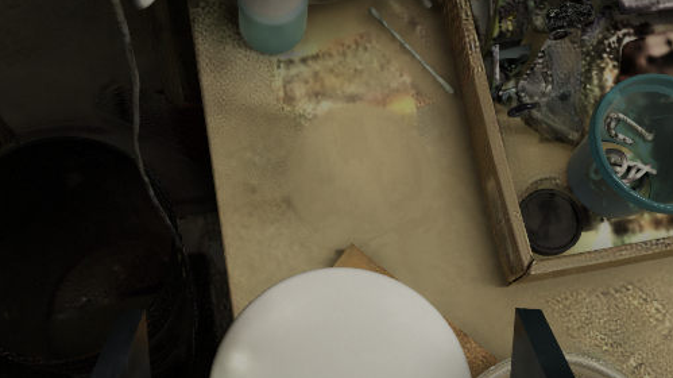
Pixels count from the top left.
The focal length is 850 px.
Along the tool axis, the small bottle at x=275, y=24 sits beyond the tool tip by 29.3 cm.
To line up with the small bottle at x=275, y=24, the gripper must shift left.
For the fingers to point right at the small bottle at x=275, y=24, the wrist-cam view says move up.
